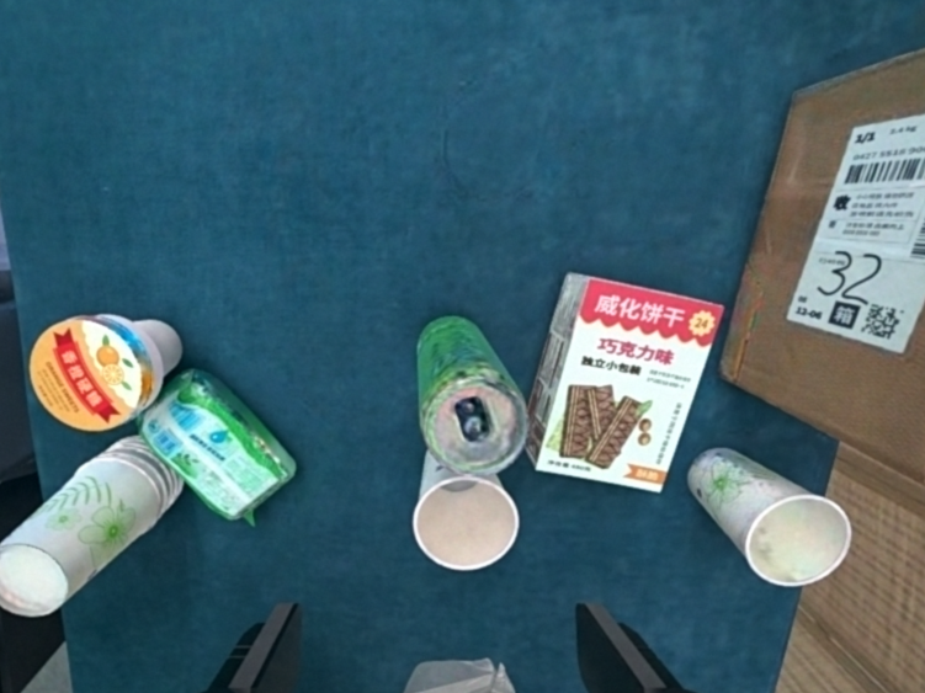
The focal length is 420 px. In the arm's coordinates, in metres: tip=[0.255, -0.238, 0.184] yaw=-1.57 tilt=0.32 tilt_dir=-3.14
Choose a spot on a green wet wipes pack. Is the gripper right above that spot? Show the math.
Green wet wipes pack: at (184, 411)
Going straight down, the gripper lands at: (424, 378)
Gap right in the image ≈ -0.189 m
Gap up in the image ≈ -0.016 m
Image right, in the arm's axes = (cos(yaw), sin(yaw)) = (cos(-1.57), sin(-1.57)) = (0.001, -1.000)
Image up, in the arm's axes = (-sin(yaw), cos(yaw)) = (1.000, 0.001)
Move = gap right × image right + gap up × image up = -0.189 × (0.001, -1.000) + (-0.016) × (1.000, 0.001) = (-0.016, 0.189) m
New position = tip + move = (0.255, -0.238) + (-0.016, 0.189) = (0.239, -0.049) m
Distance to move = √((-0.016)² + 0.189²) = 0.190 m
Lined up (within 0.02 m)? 0.190 ≥ 0.02, so no
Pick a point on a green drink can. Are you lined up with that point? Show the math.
Green drink can: at (456, 368)
Going straight down, the gripper lands at: (424, 378)
Gap right in the image ≈ 0.013 m
Gap up in the image ≈ 0.054 m
Image right, in the arm's axes = (cos(yaw), sin(yaw)) = (cos(-1.57), sin(-1.57)) = (0.001, -1.000)
Image up, in the arm's axes = (-sin(yaw), cos(yaw)) = (1.000, 0.001)
Move = gap right × image right + gap up × image up = 0.013 × (0.001, -1.000) + 0.054 × (1.000, 0.001) = (0.054, -0.013) m
New position = tip + move = (0.255, -0.238) + (0.054, -0.013) = (0.309, -0.251) m
Distance to move = √(0.054² + (-0.013)²) = 0.056 m
Lined up (within 0.02 m)? 0.056 ≥ 0.02, so no
